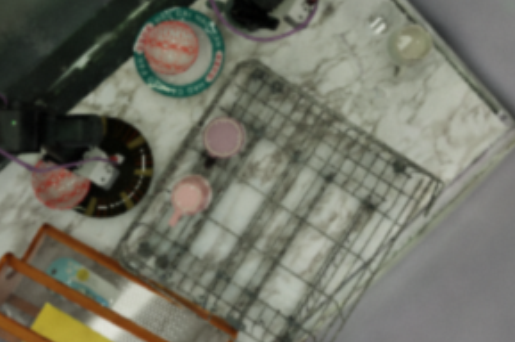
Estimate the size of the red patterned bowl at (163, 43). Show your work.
Physical span ≈ 11.7 cm
Edge pixels: (171, 21), (171, 74)
Apparent span = 74 - 21 = 53 px
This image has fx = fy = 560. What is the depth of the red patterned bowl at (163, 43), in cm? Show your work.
Depth = focal length * physical span / apparent span = 560 * 11.7 / 53 = 123.6 cm
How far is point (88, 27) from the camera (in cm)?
128.4
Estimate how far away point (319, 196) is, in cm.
124.0
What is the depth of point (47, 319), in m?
1.084
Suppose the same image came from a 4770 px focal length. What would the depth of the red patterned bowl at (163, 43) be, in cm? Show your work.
Depth = focal length * physical span / apparent span = 4770 * 11.7 / 53 = 1053.0 cm
